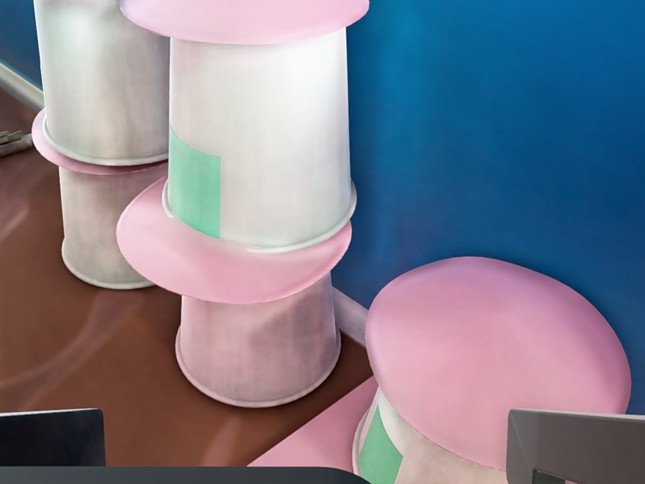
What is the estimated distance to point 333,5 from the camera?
173 millimetres

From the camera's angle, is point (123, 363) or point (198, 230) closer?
point (198, 230)

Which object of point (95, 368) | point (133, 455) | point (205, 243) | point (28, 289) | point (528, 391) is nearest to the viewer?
point (528, 391)

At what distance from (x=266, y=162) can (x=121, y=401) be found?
12.2 centimetres

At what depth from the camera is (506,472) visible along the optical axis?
0.122 metres

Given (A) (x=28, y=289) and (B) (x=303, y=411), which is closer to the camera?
(B) (x=303, y=411)

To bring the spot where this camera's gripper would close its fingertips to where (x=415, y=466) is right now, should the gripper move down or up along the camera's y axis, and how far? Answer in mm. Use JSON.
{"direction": "down", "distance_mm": 27}

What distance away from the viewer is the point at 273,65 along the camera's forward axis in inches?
6.75

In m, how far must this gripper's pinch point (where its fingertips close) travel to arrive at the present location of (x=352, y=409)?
0.123

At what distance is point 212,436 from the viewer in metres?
0.236

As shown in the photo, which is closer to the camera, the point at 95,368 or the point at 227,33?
the point at 227,33

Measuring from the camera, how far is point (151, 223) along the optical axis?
215 millimetres

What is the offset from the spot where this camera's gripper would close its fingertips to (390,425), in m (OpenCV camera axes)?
(0.024, 0.017, 0.068)

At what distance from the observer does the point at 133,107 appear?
9.11 inches

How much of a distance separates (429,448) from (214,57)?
0.125m

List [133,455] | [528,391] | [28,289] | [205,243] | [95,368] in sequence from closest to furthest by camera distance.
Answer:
1. [528,391]
2. [205,243]
3. [133,455]
4. [95,368]
5. [28,289]

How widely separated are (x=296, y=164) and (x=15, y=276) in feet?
0.586

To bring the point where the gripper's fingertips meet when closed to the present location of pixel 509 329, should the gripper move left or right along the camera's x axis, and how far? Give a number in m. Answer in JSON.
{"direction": "right", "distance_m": 0.053}

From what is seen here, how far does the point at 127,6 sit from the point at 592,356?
0.161m

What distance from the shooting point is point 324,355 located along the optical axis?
254mm

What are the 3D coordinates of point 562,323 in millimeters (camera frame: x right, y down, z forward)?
(68, 23, 176)

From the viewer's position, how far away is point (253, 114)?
0.178m

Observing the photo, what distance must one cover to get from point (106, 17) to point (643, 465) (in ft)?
0.675

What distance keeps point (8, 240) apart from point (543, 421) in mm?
291

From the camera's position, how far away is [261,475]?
0.142 ft

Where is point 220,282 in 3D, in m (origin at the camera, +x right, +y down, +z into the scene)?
(-0.032, 0.013, 0.196)

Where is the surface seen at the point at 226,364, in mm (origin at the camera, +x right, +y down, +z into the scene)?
(-36, 46, 236)
